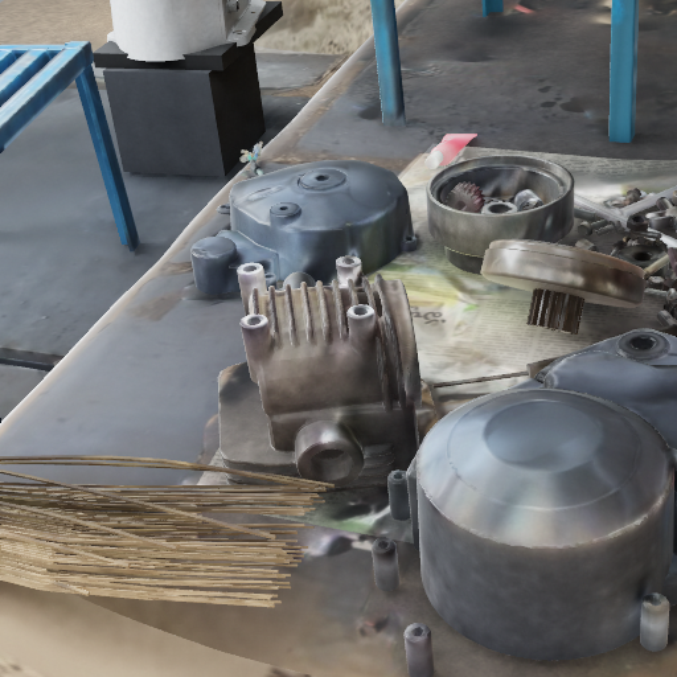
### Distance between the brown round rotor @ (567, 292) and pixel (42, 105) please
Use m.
0.576 m

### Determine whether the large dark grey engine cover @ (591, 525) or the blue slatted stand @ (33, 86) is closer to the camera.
the large dark grey engine cover

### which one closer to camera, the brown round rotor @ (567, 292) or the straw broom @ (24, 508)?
the straw broom

